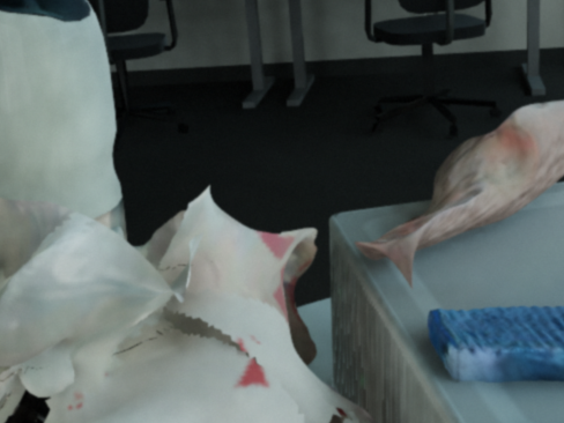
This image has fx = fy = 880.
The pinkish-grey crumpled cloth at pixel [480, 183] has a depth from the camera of 630 millimetres.
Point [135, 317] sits 473 millimetres from the camera.
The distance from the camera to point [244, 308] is 516 millimetres.
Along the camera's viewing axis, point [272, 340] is 502 millimetres out.
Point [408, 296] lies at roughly 569 millimetres from the camera.
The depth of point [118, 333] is 478 millimetres.
